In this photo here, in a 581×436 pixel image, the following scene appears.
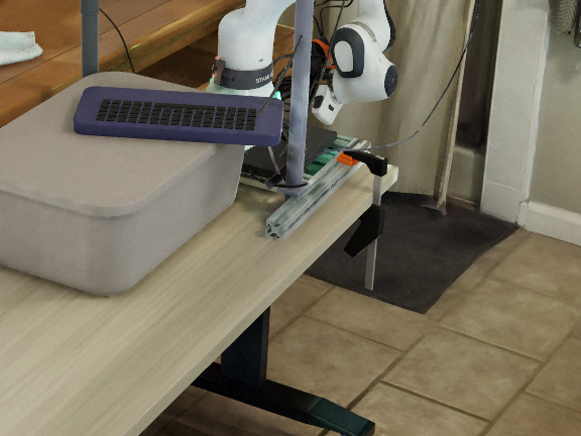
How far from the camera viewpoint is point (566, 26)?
4.199 metres

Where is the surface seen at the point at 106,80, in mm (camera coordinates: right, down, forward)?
(-355, -266, 3070)

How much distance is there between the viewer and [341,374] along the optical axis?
12.754 ft

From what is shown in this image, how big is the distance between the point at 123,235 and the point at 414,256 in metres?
1.852

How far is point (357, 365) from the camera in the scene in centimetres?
392.6

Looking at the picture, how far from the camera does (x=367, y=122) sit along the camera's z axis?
4.598 metres

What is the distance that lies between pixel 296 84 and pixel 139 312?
534 mm

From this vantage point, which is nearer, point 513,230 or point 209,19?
point 209,19

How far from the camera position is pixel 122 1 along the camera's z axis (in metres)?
3.613

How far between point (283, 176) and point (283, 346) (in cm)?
105.5

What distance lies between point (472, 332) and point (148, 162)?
1.556 metres

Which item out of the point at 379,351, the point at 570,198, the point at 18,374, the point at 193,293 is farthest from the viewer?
the point at 570,198

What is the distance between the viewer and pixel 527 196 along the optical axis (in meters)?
4.559

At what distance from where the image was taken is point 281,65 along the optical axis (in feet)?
12.332

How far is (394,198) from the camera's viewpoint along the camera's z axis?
471.1 centimetres

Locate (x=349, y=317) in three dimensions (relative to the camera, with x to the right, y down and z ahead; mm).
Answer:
(153, 257, 4124)

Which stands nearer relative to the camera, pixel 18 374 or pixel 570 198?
pixel 18 374
